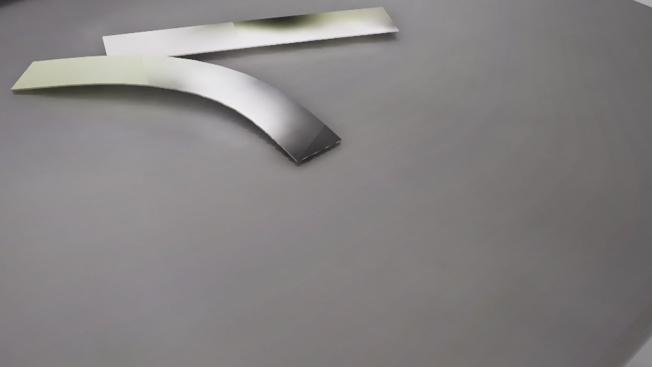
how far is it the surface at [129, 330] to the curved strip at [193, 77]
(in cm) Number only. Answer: 5.4
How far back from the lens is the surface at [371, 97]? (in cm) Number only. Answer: 15.0
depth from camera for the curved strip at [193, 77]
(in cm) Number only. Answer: 14.3
